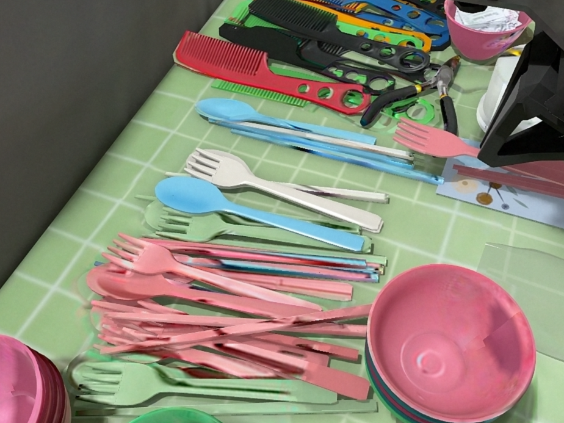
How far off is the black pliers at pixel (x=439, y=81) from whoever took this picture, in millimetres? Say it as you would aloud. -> four hundred sixteen millimetres
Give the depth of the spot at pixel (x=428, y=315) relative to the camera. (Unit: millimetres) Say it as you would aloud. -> two hundred sixty-four millimetres
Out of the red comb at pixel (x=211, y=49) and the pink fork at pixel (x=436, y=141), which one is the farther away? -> the red comb
